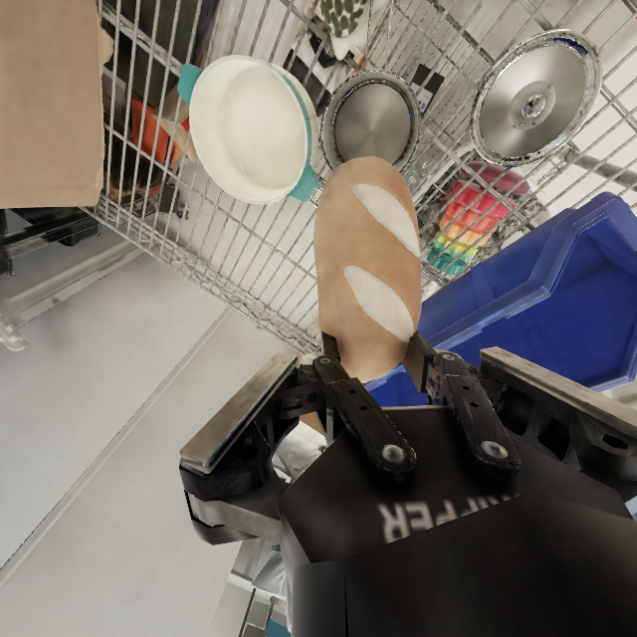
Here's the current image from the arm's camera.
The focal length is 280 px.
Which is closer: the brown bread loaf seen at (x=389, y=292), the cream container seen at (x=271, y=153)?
brown bread loaf

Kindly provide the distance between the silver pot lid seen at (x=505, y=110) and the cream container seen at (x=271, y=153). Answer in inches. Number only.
9.5

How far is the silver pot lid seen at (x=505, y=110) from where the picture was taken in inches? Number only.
10.3

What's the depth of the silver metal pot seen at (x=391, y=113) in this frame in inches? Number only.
11.2

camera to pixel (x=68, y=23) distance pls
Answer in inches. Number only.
11.6

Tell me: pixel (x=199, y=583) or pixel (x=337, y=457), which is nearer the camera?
pixel (x=337, y=457)

